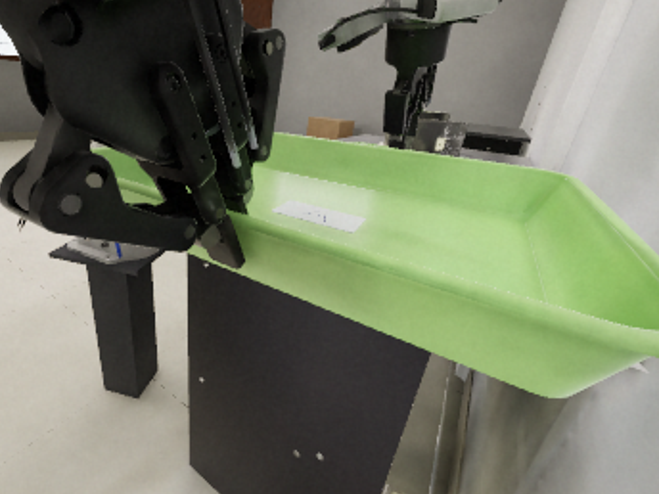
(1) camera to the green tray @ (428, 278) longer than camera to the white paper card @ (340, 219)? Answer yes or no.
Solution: no
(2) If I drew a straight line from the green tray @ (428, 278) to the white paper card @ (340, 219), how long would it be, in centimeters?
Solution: 16.2 centimetres
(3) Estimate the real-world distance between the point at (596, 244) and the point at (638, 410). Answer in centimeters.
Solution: 19.6 centimetres
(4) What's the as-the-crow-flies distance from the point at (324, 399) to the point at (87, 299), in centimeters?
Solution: 122.1 centimetres
